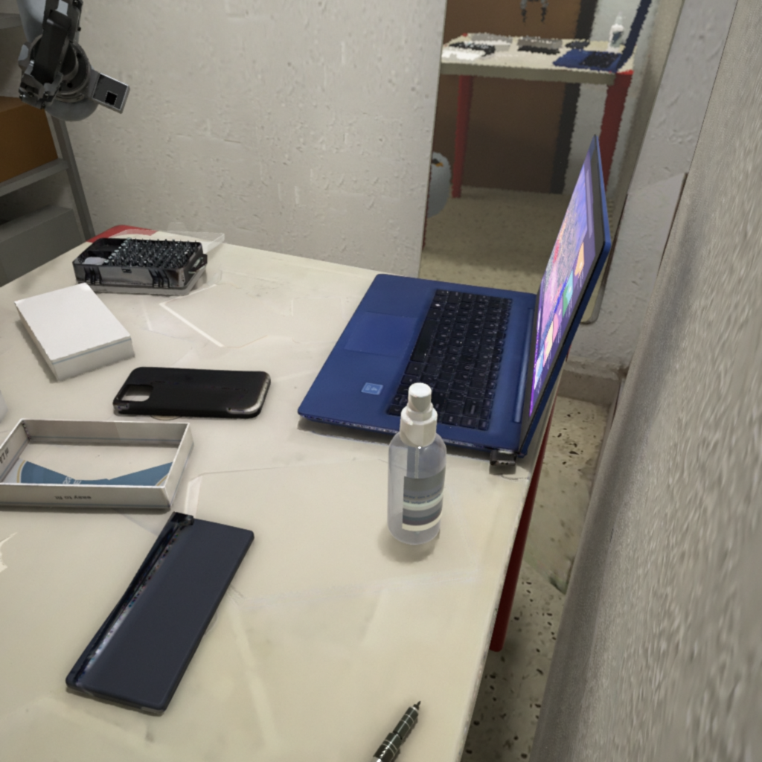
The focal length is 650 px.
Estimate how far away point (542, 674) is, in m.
1.252
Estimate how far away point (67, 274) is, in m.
0.947
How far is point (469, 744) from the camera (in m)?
1.145
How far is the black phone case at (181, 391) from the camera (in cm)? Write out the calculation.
Real span: about 16.4 cm
Edge pixels: (119, 389), (266, 395)
Apparent span = sqrt((266 - 119)^2 + (395 - 389)^2) = 147 px
Distance = focal length * real span / apparent span = 650 * 16.4 / 147 = 72.5 cm
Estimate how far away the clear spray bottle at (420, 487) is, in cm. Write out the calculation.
Real span: about 4.5 cm
Edge pixels: (387, 487), (444, 488)
Apparent span = sqrt((444 - 387)^2 + (488 - 487)^2) = 57 px
Distance = focal length * real span / apparent span = 650 * 4.5 / 57 = 51.3 cm
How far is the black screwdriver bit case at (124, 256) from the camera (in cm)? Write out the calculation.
Real span: about 17.4 cm
Edge pixels: (79, 254), (207, 260)
Apparent span = sqrt((207 - 79)^2 + (260 - 254)^2) = 128 px
Distance = focal length * real span / apparent span = 650 * 17.4 / 128 = 88.4 cm
